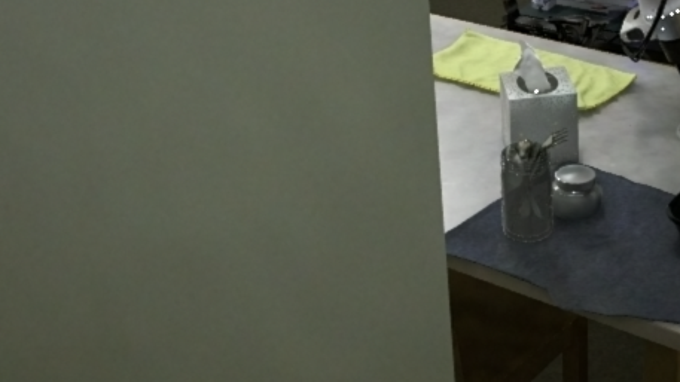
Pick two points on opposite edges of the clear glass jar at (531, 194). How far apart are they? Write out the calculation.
Real size ≈ 7.7 cm
Opposite edges: (501, 194), (553, 194)
Size in pixels = 553 - 501 = 52 px
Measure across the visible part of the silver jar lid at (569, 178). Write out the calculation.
Real size ≈ 6.2 cm
Opposite edges: (555, 178), (596, 178)
Size in pixels = 596 - 555 = 41 px
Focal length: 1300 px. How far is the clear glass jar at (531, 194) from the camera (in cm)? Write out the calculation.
Distance from the camera = focal length · real size / size in pixels = 1300 · 7.7 / 52 = 192.5 cm
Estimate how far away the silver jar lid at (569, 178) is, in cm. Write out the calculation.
Distance from the camera = focal length · real size / size in pixels = 1300 · 6.2 / 41 = 196.6 cm
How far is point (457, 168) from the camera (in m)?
2.190
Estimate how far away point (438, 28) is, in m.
2.748
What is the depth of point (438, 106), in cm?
241.2
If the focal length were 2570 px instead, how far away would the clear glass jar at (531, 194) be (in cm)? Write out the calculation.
Distance from the camera = focal length · real size / size in pixels = 2570 · 7.7 / 52 = 380.6 cm
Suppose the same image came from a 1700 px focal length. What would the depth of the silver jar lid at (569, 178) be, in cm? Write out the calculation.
Distance from the camera = focal length · real size / size in pixels = 1700 · 6.2 / 41 = 257.1 cm
